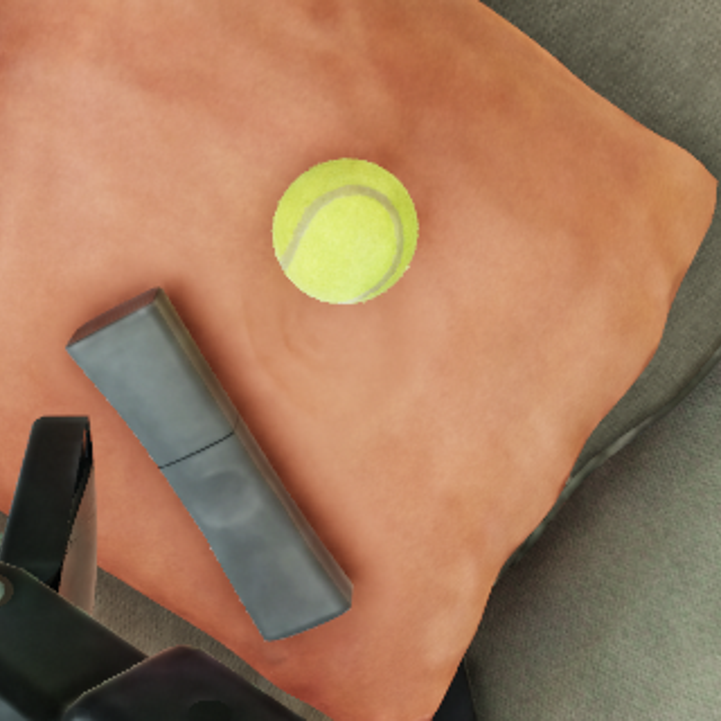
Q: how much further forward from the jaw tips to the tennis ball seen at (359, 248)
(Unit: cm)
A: About 36.1 cm.
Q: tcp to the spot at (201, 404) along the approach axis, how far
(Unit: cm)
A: About 38.8 cm.
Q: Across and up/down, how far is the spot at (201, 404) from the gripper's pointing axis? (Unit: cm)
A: 1.6 cm left, then 17.3 cm down.
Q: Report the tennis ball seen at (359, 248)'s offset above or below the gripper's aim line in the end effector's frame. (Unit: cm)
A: 8.9 cm down.
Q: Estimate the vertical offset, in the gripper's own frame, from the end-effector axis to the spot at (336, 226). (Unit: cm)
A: 7.9 cm down.
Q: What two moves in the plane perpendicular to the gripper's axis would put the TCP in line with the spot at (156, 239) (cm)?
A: 3.7 cm left, then 10.0 cm down.
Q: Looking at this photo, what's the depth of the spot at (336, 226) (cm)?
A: About 53.7 cm.
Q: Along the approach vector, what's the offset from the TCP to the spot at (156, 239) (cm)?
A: About 41.3 cm.
